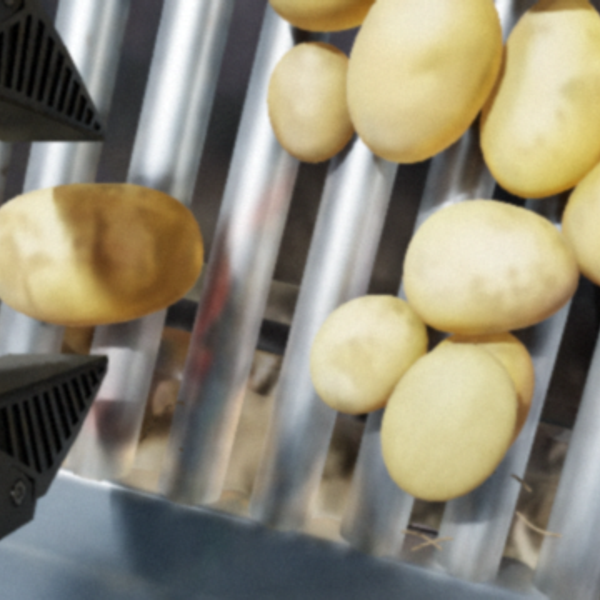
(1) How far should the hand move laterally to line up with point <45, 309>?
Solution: 0.9 cm to the left
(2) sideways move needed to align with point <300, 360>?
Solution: 6.0 cm to the right
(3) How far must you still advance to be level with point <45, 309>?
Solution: ~0.8 cm
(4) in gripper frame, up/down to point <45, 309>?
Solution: 1.7 cm down
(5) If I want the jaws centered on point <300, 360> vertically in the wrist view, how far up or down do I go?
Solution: 3.4 cm down
